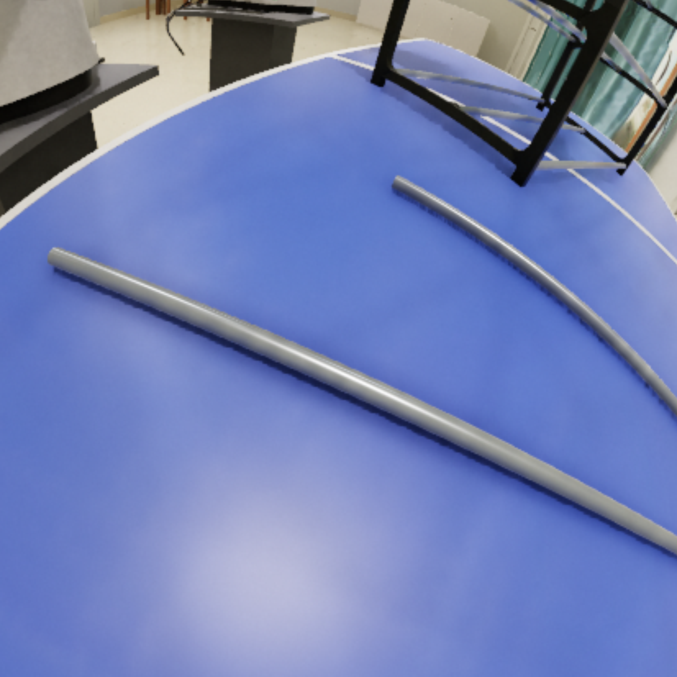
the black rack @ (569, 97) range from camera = 0.21 m.
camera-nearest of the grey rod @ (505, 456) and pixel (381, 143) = The grey rod @ (505, 456).
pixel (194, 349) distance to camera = 0.13 m.
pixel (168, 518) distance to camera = 0.09 m.
